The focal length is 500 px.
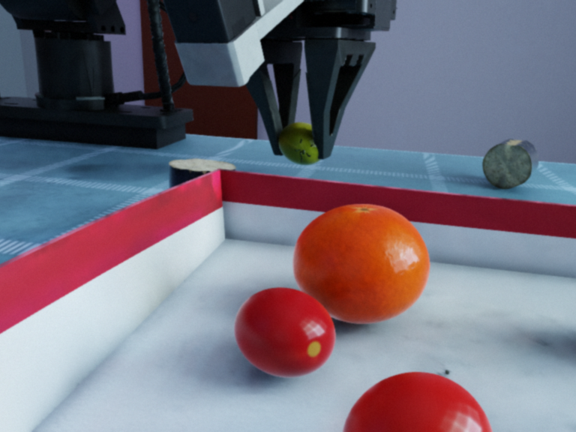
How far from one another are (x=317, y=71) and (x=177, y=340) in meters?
0.19

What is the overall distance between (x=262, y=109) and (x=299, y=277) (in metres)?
0.19

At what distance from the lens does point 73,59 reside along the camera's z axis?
433mm

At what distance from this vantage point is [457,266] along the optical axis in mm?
212

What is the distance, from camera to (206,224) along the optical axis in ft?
0.70

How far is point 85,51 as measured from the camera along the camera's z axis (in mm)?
435

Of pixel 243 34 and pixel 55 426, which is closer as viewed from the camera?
pixel 55 426

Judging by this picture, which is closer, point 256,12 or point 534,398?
point 534,398

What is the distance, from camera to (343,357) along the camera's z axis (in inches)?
5.71

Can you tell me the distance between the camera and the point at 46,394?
0.395ft

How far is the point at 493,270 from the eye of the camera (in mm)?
209

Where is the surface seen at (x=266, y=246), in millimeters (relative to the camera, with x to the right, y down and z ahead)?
(-10, 14, 226)

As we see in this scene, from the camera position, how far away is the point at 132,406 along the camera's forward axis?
123 millimetres

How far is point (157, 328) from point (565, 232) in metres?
0.16

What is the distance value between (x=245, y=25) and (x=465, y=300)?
154 millimetres

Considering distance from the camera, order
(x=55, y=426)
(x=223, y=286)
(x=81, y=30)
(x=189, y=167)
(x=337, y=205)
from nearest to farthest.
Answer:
(x=55, y=426) → (x=223, y=286) → (x=337, y=205) → (x=189, y=167) → (x=81, y=30)

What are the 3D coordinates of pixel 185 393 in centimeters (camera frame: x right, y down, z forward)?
(-2.6, 4.5, 12.8)
